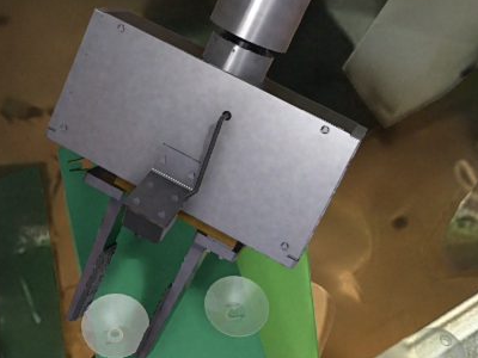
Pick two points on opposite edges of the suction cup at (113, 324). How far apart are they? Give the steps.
Actual size ≈ 4.2 cm
Edge pixels: (98, 354), (128, 296)
Apparent size = √((128 − 98)² + (354 − 296)²) = 65 px
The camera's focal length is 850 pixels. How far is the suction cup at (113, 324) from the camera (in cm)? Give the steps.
Distance from the camera = focal length × actual size ÷ apparent size = 850 × 4.2 ÷ 65 = 54.9 cm
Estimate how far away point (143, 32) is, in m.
0.48
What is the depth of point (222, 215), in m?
0.48
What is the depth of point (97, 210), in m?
0.61
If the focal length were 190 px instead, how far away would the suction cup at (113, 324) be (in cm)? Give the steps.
Distance from the camera = focal length × actual size ÷ apparent size = 190 × 4.2 ÷ 65 = 12.3 cm
